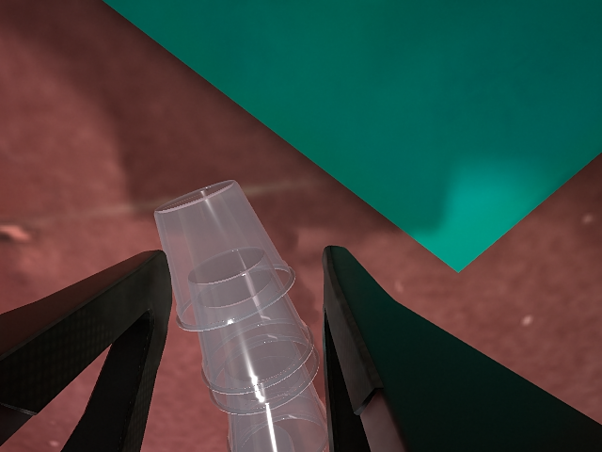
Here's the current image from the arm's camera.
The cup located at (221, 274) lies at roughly 0.128 metres from the camera.
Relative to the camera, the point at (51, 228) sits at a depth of 0.159 metres.
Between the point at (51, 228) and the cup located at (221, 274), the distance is 0.074 metres.
